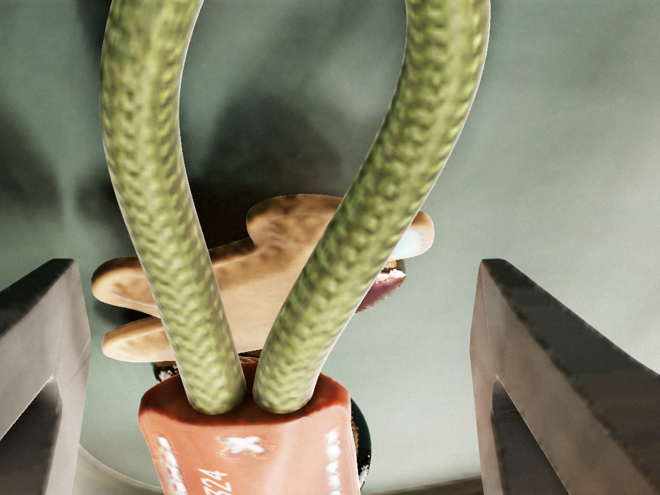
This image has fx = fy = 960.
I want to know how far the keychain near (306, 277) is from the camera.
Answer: Approximately 0.099 metres.
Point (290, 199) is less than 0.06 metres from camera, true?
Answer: no
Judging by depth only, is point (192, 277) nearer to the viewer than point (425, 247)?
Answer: yes
